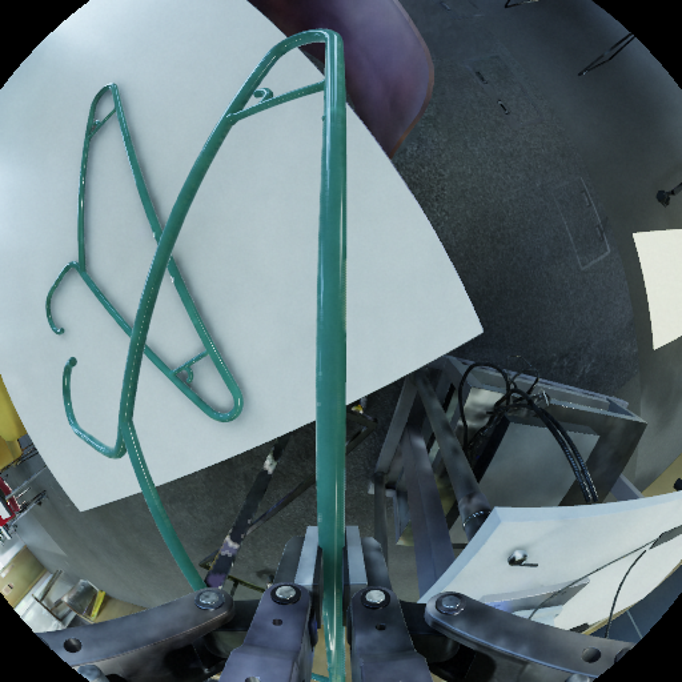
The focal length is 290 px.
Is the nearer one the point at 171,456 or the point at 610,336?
the point at 171,456

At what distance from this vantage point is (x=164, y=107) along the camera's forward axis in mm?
179

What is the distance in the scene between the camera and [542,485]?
62.7 centimetres

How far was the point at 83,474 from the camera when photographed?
309mm

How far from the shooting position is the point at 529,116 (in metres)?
0.71

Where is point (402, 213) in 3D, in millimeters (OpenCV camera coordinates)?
(45, -91, 193)

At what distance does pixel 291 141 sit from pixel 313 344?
16.0 cm

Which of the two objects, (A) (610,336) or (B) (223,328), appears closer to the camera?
(B) (223,328)

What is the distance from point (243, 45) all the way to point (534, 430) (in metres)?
0.87

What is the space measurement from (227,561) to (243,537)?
0.172 ft

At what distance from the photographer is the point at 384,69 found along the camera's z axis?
0.670 feet

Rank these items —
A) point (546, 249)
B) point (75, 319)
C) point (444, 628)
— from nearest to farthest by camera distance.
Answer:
point (444, 628) → point (75, 319) → point (546, 249)

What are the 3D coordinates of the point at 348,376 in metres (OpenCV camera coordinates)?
(0.006, 0.027, 0.225)

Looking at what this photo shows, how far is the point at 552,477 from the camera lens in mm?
619

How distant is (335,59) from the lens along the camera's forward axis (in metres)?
0.09

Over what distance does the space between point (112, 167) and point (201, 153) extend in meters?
0.21

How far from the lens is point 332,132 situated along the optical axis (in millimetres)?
82

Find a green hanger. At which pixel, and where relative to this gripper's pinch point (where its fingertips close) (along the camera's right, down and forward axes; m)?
(325, 437), offset (-0.002, -0.053, -0.017)
